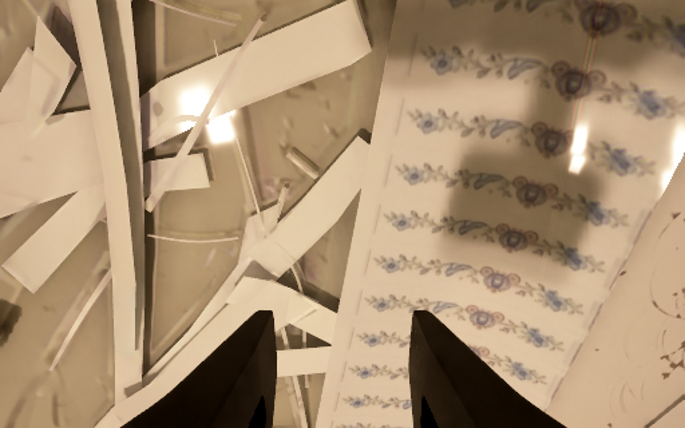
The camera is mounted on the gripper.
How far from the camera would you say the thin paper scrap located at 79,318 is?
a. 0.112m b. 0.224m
b
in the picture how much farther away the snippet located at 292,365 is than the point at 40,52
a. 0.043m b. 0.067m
b
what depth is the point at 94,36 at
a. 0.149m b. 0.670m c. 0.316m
a
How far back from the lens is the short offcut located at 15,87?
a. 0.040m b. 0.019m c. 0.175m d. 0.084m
c
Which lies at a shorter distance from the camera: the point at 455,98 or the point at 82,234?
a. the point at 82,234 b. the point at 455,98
b
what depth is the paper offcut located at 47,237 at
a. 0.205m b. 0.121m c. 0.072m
a
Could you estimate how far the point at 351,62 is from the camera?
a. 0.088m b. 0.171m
b
